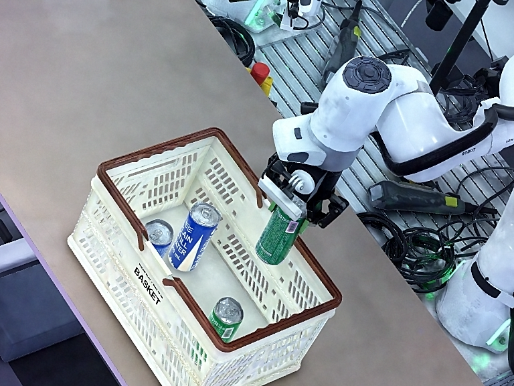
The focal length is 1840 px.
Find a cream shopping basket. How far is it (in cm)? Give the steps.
Pixel: (162, 327)
Edges: (127, 153), (277, 378)
Size in the image = sqrt((277 - 127)^2 + (378 - 153)^2) = 270 px
Physical size ≈ 44.9 cm
Distance = focal length * physical size / size in the image = 1840 * 44.9 / 270 = 306.0 cm
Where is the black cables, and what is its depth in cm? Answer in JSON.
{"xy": [404, 245], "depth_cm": 345.1}
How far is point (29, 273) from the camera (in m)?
4.03
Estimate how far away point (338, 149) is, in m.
2.69
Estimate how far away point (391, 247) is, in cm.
348.6
